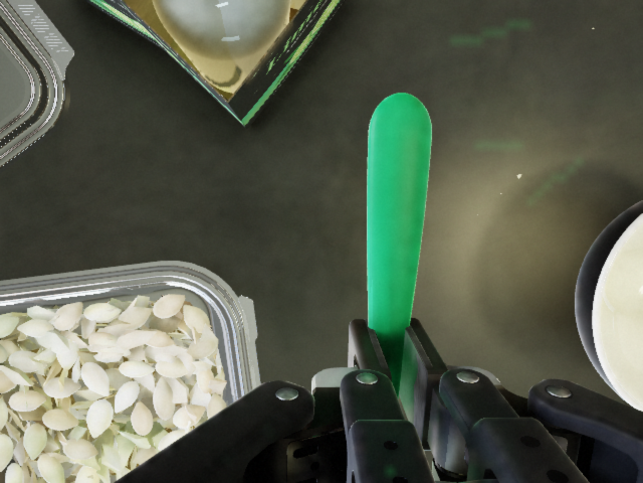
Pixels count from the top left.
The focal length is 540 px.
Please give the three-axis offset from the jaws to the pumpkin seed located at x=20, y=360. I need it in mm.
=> Approximately 152 millimeters to the left, 40 millimeters down and 79 millimeters forward.
